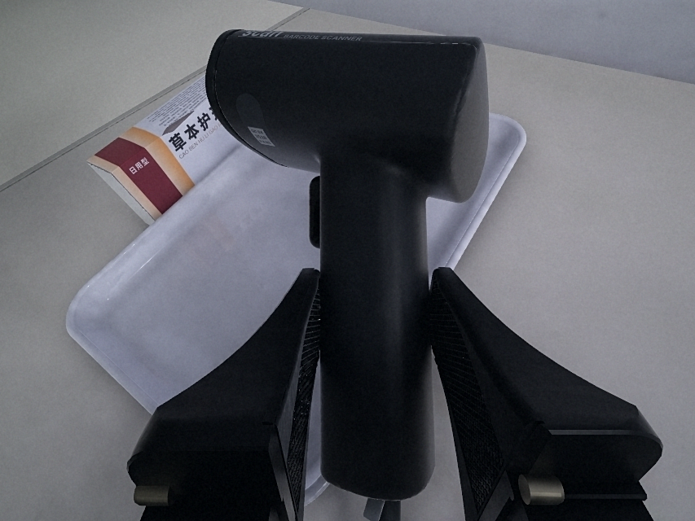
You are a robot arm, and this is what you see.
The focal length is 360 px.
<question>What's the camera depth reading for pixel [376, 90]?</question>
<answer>9.9 cm</answer>
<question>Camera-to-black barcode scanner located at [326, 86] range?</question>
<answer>10.6 cm</answer>
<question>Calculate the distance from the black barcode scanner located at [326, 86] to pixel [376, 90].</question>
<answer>1.7 cm</answer>
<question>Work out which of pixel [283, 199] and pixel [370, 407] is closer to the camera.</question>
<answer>pixel [370, 407]</answer>
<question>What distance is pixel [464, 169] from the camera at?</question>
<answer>12.0 cm</answer>
